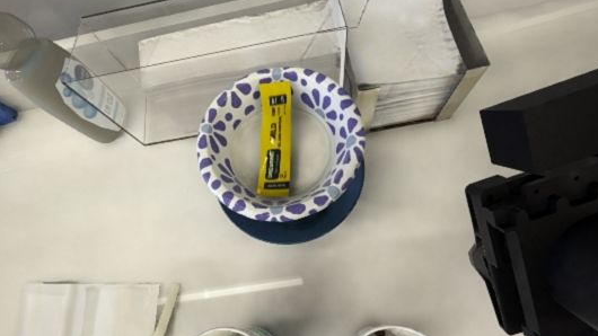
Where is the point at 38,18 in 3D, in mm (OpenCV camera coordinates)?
(-333, -191, 376)

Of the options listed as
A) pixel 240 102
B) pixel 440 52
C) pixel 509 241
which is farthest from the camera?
pixel 440 52

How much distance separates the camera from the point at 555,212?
15.3 centimetres

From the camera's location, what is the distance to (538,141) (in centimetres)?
11.4

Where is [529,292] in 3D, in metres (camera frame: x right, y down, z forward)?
(0.120, 0.065, 0.161)

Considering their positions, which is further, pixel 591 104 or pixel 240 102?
pixel 240 102

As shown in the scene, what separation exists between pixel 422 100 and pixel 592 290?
0.29m

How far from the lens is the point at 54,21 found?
38.3 cm

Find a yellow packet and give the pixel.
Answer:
(275, 100)

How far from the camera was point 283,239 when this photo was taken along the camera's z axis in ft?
1.08

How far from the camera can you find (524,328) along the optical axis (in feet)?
0.59

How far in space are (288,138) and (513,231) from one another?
18.3 cm

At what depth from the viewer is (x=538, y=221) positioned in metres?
0.15

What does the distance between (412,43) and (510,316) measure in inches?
11.82

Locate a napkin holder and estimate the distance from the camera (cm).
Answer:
(359, 97), 33.7 cm

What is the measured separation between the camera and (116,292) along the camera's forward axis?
0.38 meters

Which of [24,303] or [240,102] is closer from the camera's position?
[240,102]

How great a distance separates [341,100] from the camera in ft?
0.90

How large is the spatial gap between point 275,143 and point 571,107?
0.670ft
